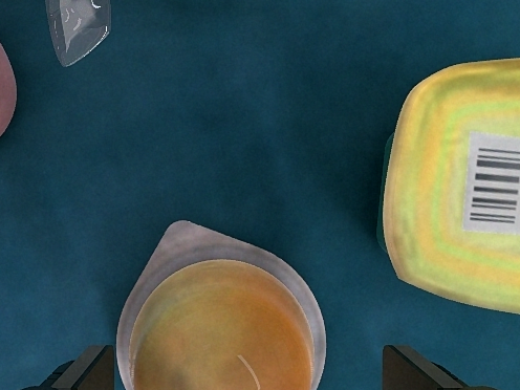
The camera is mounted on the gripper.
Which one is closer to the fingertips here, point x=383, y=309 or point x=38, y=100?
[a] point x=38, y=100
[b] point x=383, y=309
[b] point x=383, y=309
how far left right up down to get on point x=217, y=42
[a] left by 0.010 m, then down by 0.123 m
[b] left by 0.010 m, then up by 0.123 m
[b] left by 0.010 m, then up by 0.123 m
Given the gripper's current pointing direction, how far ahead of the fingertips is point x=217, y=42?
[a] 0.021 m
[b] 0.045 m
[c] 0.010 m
[b] 0.045 m
